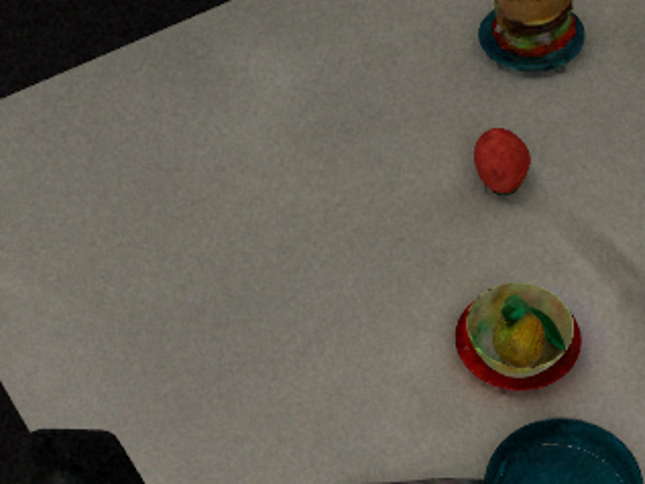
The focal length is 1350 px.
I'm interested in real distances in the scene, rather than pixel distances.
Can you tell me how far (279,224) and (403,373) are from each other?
189 mm

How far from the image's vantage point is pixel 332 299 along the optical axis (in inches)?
43.30

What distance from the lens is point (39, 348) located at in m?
1.098

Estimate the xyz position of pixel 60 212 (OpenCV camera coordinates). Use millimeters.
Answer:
(-222, -24, 1191)

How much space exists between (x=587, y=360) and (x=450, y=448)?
132 mm

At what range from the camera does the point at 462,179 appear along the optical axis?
1.171 m

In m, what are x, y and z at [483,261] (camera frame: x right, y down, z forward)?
(0.132, 0.016, 1.110)

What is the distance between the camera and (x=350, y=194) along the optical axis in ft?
3.847

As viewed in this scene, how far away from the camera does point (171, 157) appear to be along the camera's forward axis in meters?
1.221

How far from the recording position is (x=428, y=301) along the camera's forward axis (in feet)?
3.571

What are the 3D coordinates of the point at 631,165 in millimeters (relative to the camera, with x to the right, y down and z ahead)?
(269, -67, 1162)

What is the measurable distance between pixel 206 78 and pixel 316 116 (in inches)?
4.63

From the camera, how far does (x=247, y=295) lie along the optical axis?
3.647 ft

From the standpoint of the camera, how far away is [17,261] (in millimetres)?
1160

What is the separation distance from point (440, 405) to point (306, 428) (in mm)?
103

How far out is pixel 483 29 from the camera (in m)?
1.277

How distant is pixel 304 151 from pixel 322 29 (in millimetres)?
161
